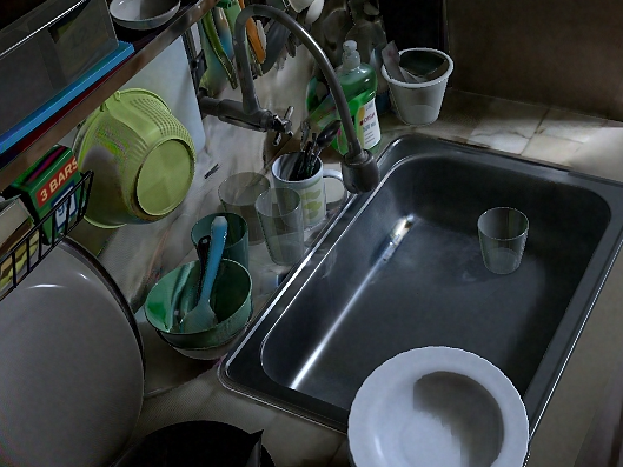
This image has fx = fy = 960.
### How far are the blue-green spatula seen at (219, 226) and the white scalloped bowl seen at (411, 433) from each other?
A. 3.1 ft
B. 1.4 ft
B

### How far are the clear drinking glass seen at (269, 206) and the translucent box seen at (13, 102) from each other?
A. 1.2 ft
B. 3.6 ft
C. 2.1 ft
C

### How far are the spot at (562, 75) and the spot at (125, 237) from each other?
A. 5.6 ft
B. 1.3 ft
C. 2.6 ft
C

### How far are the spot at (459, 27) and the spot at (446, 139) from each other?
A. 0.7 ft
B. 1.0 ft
A

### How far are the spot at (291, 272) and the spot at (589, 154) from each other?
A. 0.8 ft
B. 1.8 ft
B

